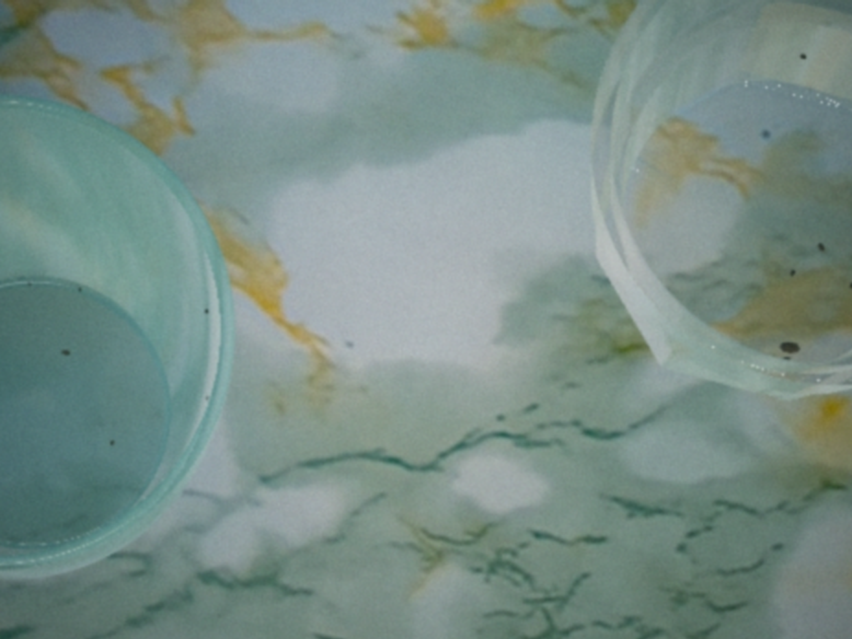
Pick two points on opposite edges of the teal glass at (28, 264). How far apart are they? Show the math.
Actual size ≈ 8.1 cm
Edge pixels: (28, 95), (28, 577)
Size in pixels = 577 - 95 = 482 px
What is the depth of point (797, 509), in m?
0.72
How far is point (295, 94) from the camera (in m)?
0.73
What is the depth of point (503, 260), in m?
0.73
